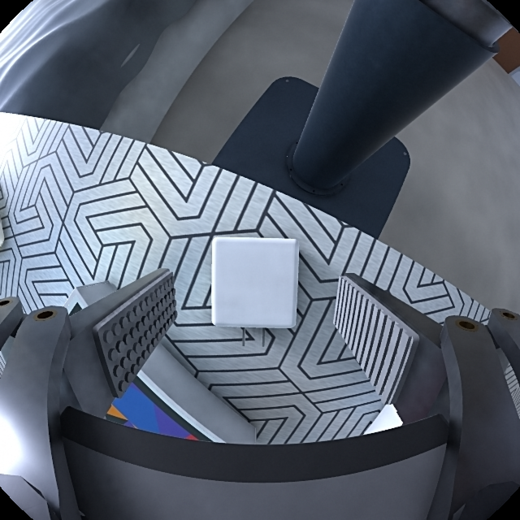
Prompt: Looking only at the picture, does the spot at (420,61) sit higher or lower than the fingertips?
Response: Higher.

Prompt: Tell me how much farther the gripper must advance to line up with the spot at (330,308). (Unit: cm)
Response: Approx. 5.3 centimeters.

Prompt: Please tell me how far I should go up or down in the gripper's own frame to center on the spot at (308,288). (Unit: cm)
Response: Down: 1.7 centimeters.

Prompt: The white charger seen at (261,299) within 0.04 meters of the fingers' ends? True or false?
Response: True.

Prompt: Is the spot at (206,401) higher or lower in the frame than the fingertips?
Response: Lower.

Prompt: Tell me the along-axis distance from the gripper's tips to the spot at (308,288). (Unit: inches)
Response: Approx. 2.2 inches.

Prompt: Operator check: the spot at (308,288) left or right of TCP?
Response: Right.

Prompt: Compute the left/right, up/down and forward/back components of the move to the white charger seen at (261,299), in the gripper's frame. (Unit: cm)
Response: Right: 0.2 centimeters; down: 1.3 centimeters; forward: 2.6 centimeters.

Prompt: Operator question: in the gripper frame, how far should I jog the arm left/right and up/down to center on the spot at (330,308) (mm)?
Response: Right: 52 millimeters; down: 31 millimeters.

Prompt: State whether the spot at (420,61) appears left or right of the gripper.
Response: Right.

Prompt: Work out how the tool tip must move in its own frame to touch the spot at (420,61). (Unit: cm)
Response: Right: 15.1 centimeters; up: 19.0 centimeters; forward: 6.3 centimeters.

